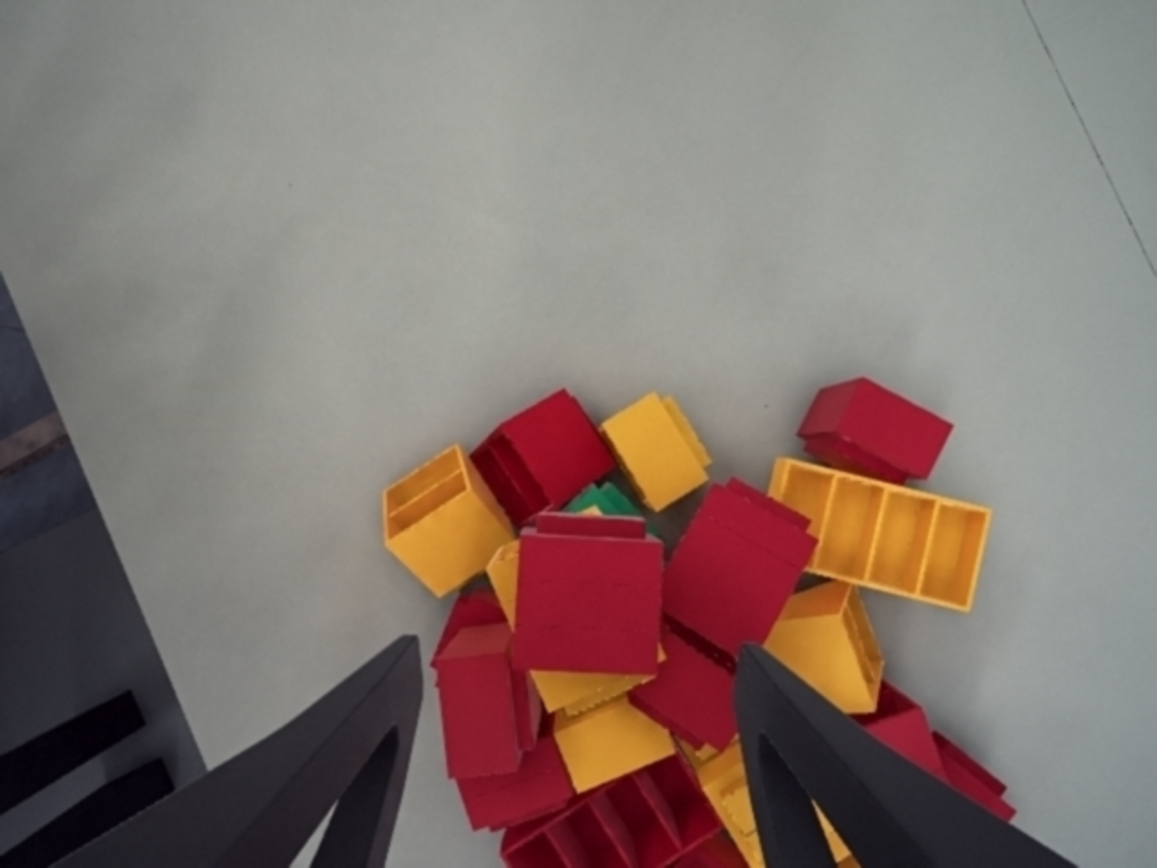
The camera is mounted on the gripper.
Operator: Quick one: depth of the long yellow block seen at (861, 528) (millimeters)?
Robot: 181 mm or so.
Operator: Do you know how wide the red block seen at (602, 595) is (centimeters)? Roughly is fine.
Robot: That'd be about 3 cm.
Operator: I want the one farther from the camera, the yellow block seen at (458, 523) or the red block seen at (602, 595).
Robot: The more distant is the yellow block.
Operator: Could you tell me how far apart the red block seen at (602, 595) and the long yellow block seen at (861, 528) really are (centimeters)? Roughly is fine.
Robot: It comes to 10 cm.
